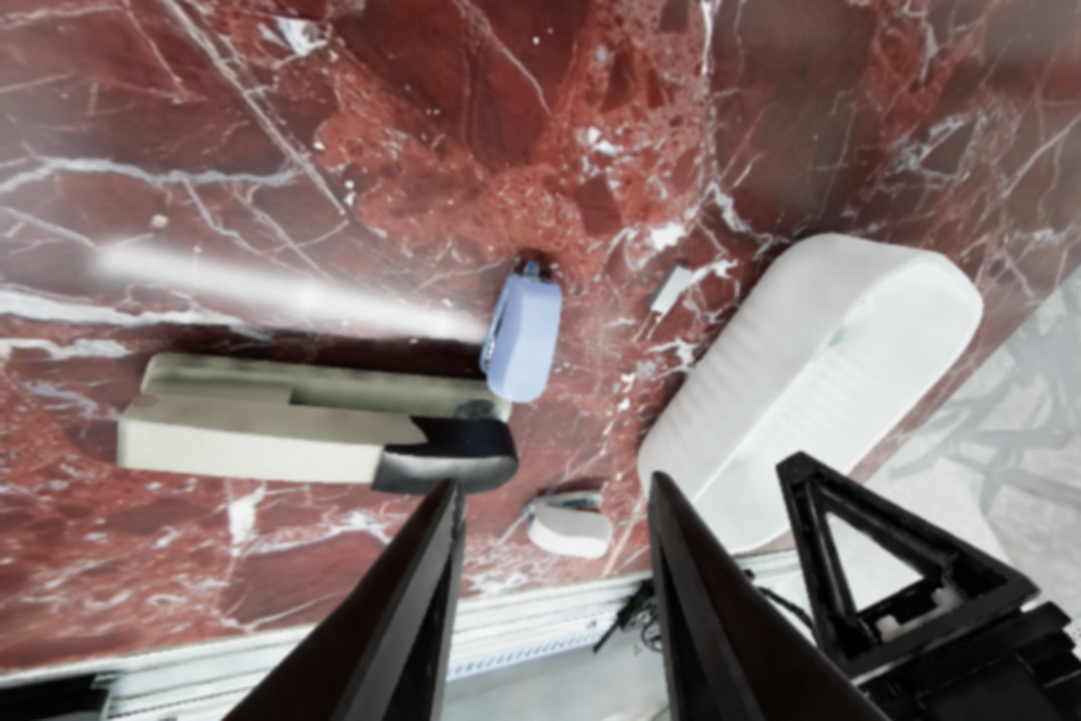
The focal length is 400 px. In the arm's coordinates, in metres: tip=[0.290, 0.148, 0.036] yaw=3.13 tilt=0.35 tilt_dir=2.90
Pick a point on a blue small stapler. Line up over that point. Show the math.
Blue small stapler: pixel (534, 331)
Going straight down, the gripper lands at: (470, 277)
Gap right in the image ≈ 0.021 m
Gap up in the image ≈ -0.015 m
Image right, in the arm's axes = (cos(yaw), sin(yaw)) = (cos(3.13), sin(3.13)) = (-1.000, 0.012)
Image up, in the arm's axes = (-sin(yaw), cos(yaw)) = (-0.012, -1.000)
Move = gap right * image right + gap up * image up = 0.021 * (-1.000, 0.012) + (-0.015) * (-0.012, -1.000) = (-0.021, 0.015) m
Target = tip + move = (0.290, 0.148) + (-0.021, 0.015) = (0.269, 0.163) m
Distance to move = sqrt((-0.021)^2 + 0.015^2) = 0.026 m
Lined up before moving (within 0.02 m)? 0.026 >= 0.02, so no
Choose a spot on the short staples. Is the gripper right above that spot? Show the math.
Short staples: pixel (671, 288)
Going straight down, the gripper lands at: (470, 277)
Gap right in the image ≈ 0.109 m
Gap up in the image ≈ -0.025 m
Image right, in the arm's axes = (cos(yaw), sin(yaw)) = (cos(3.13), sin(3.13)) = (-1.000, 0.012)
Image up, in the arm's axes = (-sin(yaw), cos(yaw)) = (-0.012, -1.000)
Move = gap right * image right + gap up * image up = 0.109 * (-1.000, 0.012) + (-0.025) * (-0.012, -1.000) = (-0.109, 0.026) m
Target = tip + move = (0.290, 0.148) + (-0.109, 0.026) = (0.181, 0.174) m
Distance to move = sqrt((-0.109)^2 + 0.026^2) = 0.112 m
Lined up (within 0.02 m)? 0.112 >= 0.02, so no
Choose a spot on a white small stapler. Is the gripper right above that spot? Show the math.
White small stapler: pixel (550, 523)
Going straight down, the gripper lands at: (470, 277)
Gap right in the image ≈ 0.025 m
Gap up in the image ≈ -0.188 m
Image right, in the arm's axes = (cos(yaw), sin(yaw)) = (cos(3.13), sin(3.13)) = (-1.000, 0.012)
Image up, in the arm's axes = (-sin(yaw), cos(yaw)) = (-0.012, -1.000)
Move = gap right * image right + gap up * image up = 0.025 * (-1.000, 0.012) + (-0.188) * (-0.012, -1.000) = (-0.023, 0.188) m
Target = tip + move = (0.290, 0.148) + (-0.023, 0.188) = (0.267, 0.336) m
Distance to move = sqrt((-0.023)^2 + 0.188^2) = 0.189 m
Lined up (within 0.02 m)? 0.189 >= 0.02, so no
